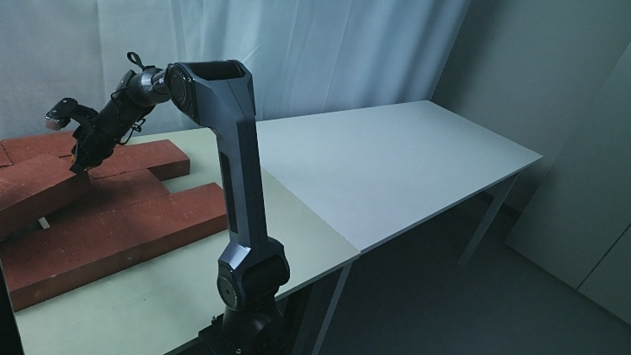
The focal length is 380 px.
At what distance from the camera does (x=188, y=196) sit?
86.1 cm

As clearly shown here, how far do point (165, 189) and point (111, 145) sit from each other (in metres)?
0.176

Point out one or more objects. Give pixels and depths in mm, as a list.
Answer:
- red brick [62, 258]: 641 mm

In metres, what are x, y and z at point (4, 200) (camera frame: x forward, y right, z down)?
(0.624, -0.514, 0.038)

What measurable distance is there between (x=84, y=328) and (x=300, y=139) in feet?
2.995

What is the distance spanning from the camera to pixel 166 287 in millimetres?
701

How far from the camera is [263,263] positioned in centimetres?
55.1

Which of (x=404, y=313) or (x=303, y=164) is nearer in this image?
(x=303, y=164)

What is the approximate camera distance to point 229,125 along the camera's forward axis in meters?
0.473

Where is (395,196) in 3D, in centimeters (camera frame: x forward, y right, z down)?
(117.7, 25.1, 6.0)

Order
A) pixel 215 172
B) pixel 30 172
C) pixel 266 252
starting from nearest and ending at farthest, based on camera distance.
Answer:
pixel 266 252 < pixel 30 172 < pixel 215 172

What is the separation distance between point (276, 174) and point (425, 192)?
0.496 metres

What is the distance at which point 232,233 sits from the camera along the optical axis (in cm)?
53.4

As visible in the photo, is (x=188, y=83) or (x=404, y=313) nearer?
(x=188, y=83)

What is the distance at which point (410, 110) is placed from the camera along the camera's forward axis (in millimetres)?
1977

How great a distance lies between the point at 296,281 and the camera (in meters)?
0.785

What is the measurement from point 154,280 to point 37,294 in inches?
6.96

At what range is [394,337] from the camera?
1.655m
